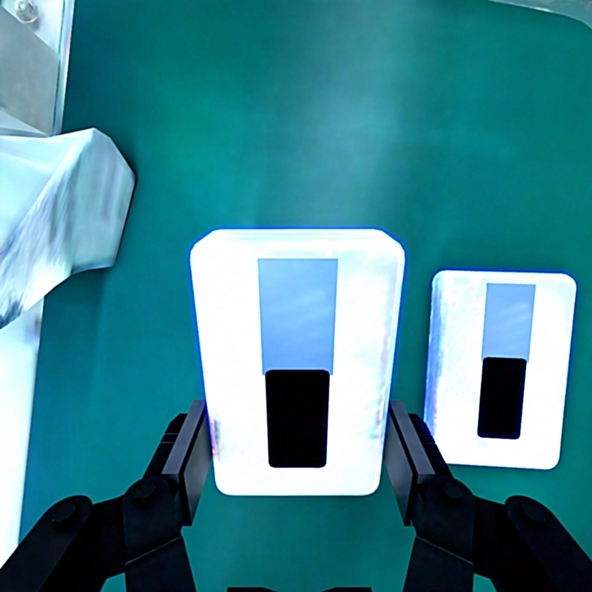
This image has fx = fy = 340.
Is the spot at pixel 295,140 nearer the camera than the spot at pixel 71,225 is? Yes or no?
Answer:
no
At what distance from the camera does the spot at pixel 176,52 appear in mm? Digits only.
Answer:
195
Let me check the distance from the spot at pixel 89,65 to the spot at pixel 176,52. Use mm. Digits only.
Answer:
53
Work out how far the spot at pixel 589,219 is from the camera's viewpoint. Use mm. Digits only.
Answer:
189
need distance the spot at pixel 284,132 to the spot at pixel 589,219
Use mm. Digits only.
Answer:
178
